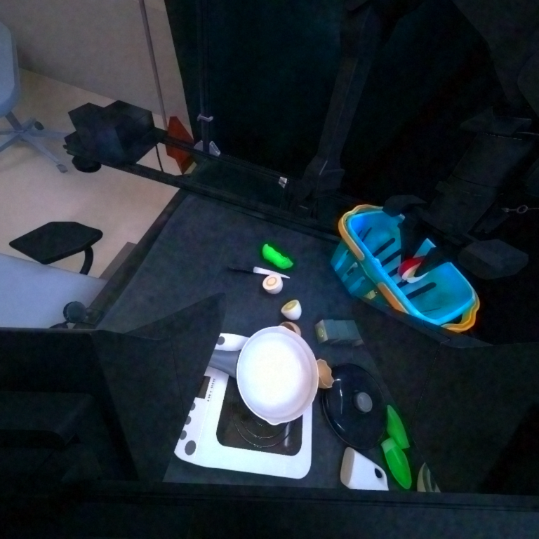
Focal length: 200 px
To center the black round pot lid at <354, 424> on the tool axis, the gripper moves 0.12 m to the right and 0.27 m down.
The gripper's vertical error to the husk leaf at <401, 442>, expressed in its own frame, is 0.30 m down.
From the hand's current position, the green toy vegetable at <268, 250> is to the left.
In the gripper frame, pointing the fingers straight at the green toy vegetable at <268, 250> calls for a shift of 0.02 m to the left and 0.05 m down.
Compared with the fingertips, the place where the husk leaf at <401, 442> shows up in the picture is lower.
